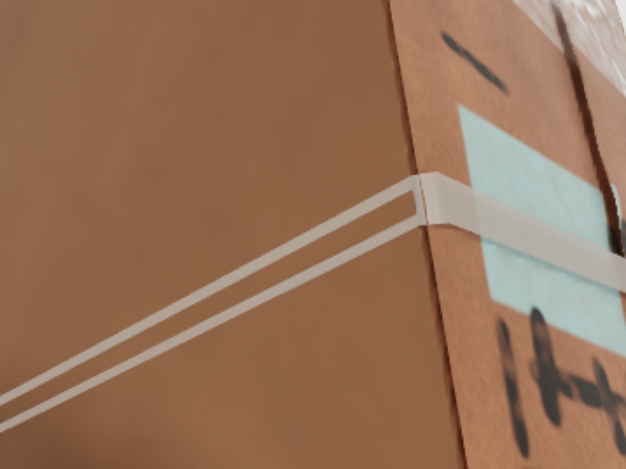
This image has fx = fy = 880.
- Checking: how far is the brown cardboard box seen at [404, 272] from my camera right now, in mm?
- 146 mm
- Checking: how far is the spot at pixel [42, 240] from my camera right now, in mm?
- 232 mm
- Checking: how far is the spot at pixel [569, 160] from my camera right now, in mm?
- 217 mm
